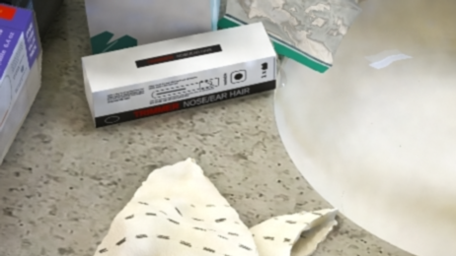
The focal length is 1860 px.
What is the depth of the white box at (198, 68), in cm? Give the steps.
Real size ≈ 16.0 cm
Edge pixels: (85, 93), (277, 52)
Size in pixels = √((277 - 85)² + (93 - 52)²) = 196 px
Distance from the camera = focal length × real size / size in pixels = 1860 × 16.0 / 196 = 151.8 cm
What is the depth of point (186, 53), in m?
1.519
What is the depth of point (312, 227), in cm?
145.5
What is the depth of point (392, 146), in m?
1.683
